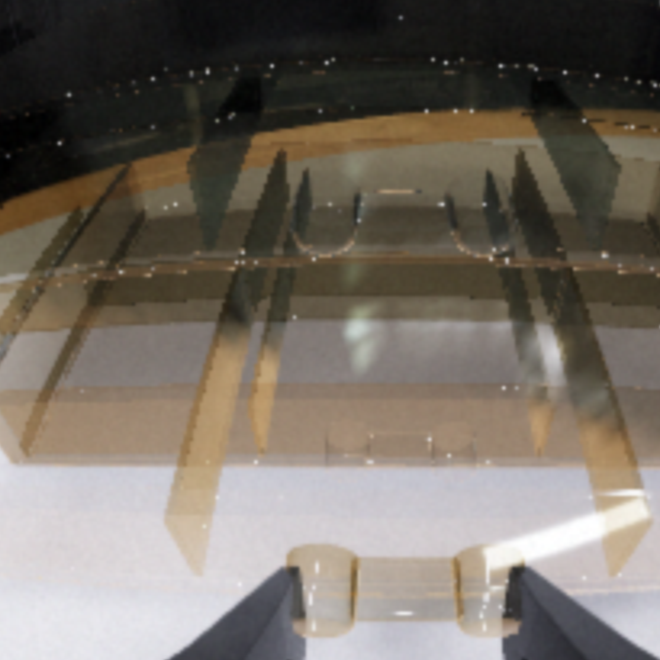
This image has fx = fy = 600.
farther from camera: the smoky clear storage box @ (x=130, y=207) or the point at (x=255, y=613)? The smoky clear storage box @ (x=130, y=207).
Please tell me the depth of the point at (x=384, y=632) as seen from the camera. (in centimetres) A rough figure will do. 12 cm.
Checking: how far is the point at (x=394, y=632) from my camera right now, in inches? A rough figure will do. 5 in.
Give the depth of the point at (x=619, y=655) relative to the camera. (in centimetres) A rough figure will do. 5 cm.
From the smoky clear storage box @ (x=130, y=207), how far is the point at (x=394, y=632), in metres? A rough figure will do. 0.10 m.
